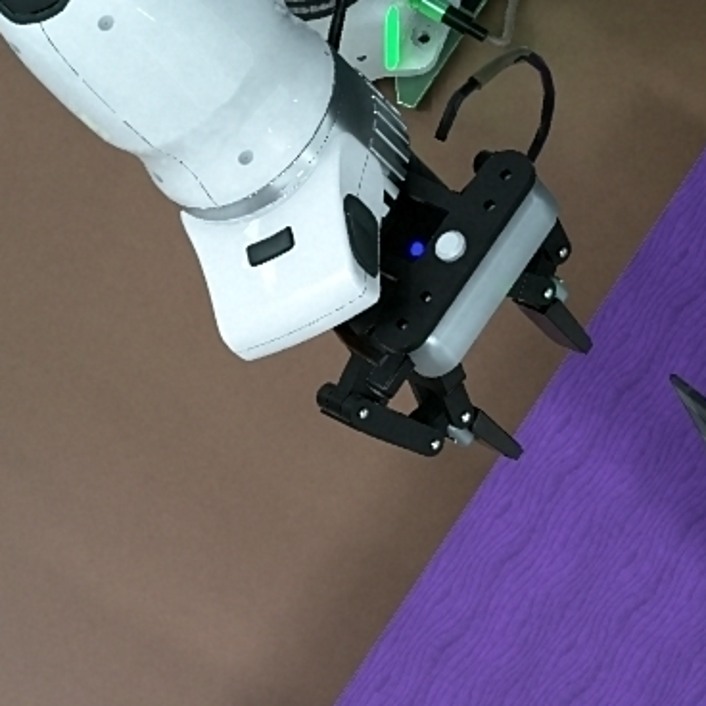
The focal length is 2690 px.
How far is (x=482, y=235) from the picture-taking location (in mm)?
1046

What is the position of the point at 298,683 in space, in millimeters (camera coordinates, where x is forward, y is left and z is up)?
(1697, 35, -209)

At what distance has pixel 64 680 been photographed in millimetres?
1707

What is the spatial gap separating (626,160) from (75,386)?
38.9cm

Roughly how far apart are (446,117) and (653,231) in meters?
0.59

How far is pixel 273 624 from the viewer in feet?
5.60

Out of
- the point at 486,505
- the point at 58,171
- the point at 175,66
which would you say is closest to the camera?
the point at 175,66

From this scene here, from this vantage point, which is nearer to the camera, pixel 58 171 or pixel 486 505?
pixel 486 505

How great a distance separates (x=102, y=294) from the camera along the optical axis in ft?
5.79

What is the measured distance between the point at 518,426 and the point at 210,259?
0.70 meters

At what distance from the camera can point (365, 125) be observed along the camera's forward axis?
105.5 centimetres

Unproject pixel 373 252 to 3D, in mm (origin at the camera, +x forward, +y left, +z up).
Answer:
(1039, -8, 39)

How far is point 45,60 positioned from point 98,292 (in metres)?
0.78

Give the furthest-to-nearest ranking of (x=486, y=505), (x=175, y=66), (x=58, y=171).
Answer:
(x=58, y=171) > (x=486, y=505) > (x=175, y=66)

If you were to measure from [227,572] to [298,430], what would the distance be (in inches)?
4.03

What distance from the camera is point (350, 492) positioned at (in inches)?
67.83

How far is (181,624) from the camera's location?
171.1cm

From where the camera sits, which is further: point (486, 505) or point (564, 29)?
point (564, 29)

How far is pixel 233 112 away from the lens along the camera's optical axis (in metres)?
1.01

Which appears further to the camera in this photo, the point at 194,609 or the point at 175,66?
the point at 194,609

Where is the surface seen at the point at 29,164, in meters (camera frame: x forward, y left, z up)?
(1.787, 0.214, 0.125)

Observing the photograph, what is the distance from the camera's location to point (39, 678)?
170.8cm

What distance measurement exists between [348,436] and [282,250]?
0.70 meters
